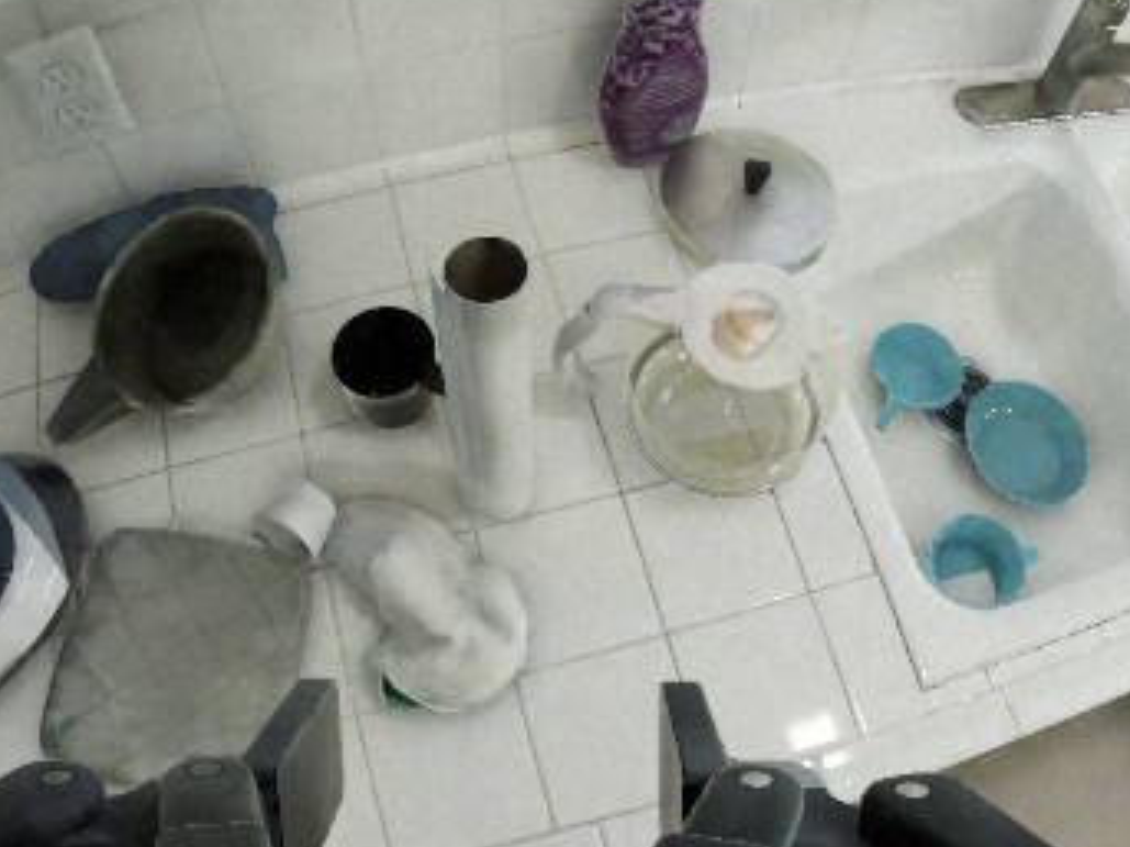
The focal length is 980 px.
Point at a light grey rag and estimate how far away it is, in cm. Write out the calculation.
Location: (413, 581)
Edge pixels: (404, 501), (469, 708)
Size in pixels = √((469 − 404)² + (708 − 501)²) = 217 px
Actual size ≈ 15.8 cm
Distance from the camera = focal length × actual size / size in pixels = 980 × 15.8 / 217 = 71.4 cm
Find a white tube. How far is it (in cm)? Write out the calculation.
Location: (476, 281)
Edge pixels: (444, 377), (529, 377)
Size in pixels = 529 − 444 = 85 px
Actual size ≈ 4.7 cm
Distance from the camera = focal length × actual size / size in pixels = 980 × 4.7 / 85 = 54.2 cm
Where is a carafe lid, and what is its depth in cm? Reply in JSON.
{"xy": [759, 304], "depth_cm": 62.5}
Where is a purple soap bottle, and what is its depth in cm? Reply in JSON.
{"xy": [667, 60], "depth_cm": 73.2}
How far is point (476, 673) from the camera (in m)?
0.650
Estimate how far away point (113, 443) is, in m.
0.736
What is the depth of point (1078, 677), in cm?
67.3
